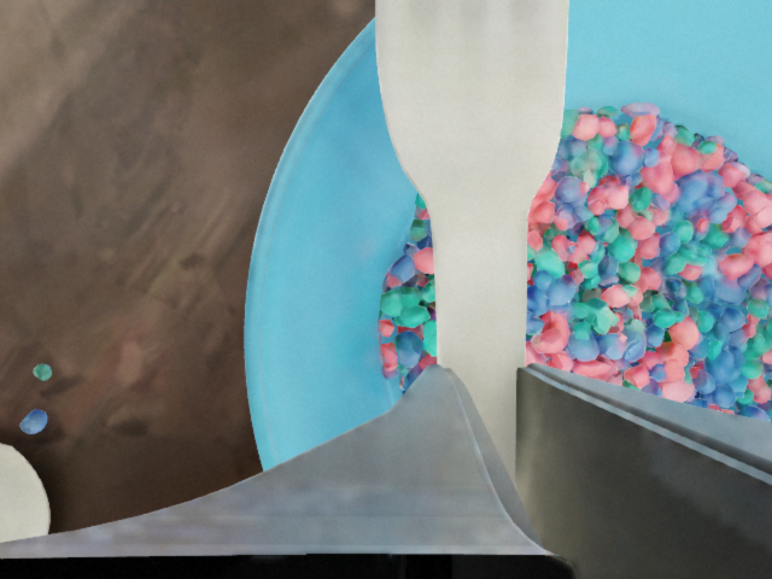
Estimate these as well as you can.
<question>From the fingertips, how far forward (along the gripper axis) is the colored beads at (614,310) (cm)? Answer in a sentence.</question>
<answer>The forward distance from the fingertips along the approach axis to the colored beads at (614,310) is 8.7 centimeters.</answer>
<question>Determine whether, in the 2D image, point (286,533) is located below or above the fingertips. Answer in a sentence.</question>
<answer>Point (286,533) appears below the fingertips in the 2D image.</answer>
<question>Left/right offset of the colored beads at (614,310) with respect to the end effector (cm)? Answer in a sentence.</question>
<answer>In the left-right direction, the colored beads at (614,310) are displaced from the claw by 4.9 centimeters to the right.</answer>
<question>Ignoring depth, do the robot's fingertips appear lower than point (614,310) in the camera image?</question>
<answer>Yes.</answer>
